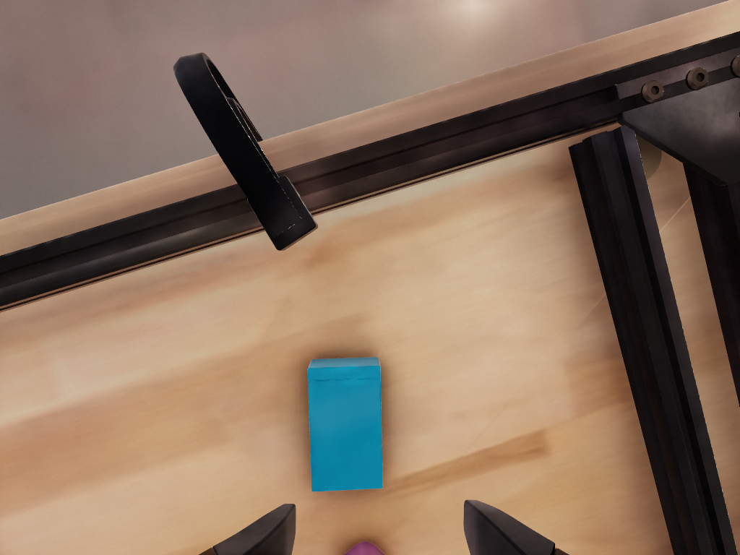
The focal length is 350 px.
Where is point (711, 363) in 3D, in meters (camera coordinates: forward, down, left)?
(0.180, 0.045, -0.178)

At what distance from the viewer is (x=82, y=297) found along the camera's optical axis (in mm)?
164

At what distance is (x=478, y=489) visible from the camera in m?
0.179

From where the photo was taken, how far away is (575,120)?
0.149 meters

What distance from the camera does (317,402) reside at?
0.513 ft

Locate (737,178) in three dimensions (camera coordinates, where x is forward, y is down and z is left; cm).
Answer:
(15.4, -4.4, -16.3)

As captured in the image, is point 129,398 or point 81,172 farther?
point 81,172

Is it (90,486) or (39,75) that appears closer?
(90,486)

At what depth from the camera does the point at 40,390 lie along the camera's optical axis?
16.6 cm

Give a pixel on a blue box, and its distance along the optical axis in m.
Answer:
[355, 439], 0.158 m

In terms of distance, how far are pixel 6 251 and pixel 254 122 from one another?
0.963 m

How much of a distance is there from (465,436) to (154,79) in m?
1.228

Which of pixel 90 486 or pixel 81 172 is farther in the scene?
pixel 81 172

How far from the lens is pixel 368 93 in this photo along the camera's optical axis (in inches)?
39.81

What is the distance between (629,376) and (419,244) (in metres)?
0.128

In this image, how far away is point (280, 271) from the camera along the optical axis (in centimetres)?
16.7

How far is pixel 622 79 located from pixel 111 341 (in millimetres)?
260

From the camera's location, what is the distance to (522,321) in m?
0.174
